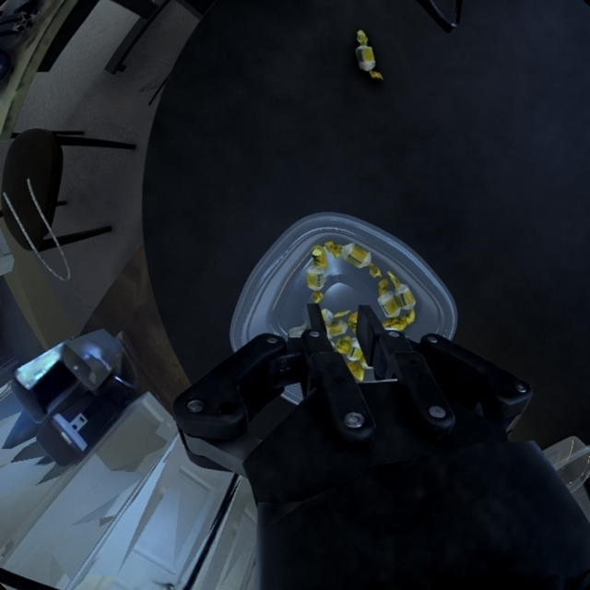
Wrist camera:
Input: The surface at 206,383 and the surface at 234,266: which is further from the camera?
Output: surface at 234,266
Input: Say how far the surface at 419,454 is from the sweet at 317,274. Report lengths in cm. Leave out the unit.
Output: 20.1
Input: Need to know if the surface at 371,58 is further from the camera than the surface at 419,454. True or false?
Output: true
Input: what is distance of the surface at 98,49 to the camera
Report lengths in cm. Leave out the unit.
Output: 81.6
